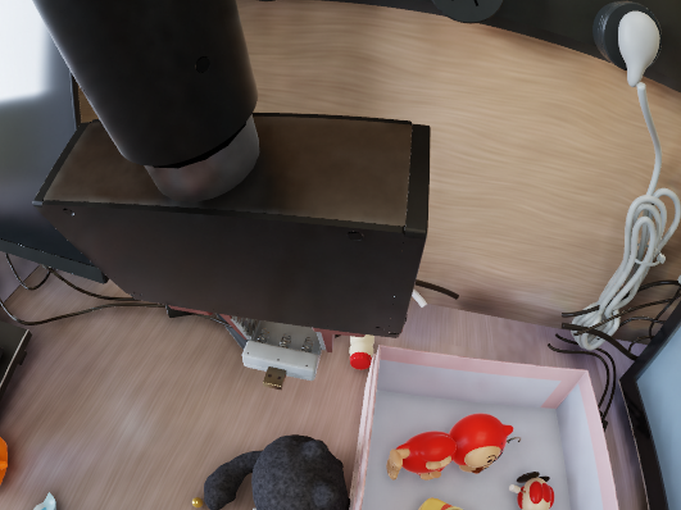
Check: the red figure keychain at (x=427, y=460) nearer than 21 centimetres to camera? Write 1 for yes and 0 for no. 0
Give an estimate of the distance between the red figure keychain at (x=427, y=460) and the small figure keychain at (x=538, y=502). 9.9 centimetres.
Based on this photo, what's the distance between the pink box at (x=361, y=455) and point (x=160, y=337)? 23.9 centimetres.
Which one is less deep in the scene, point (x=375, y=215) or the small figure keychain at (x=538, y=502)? Point (x=375, y=215).
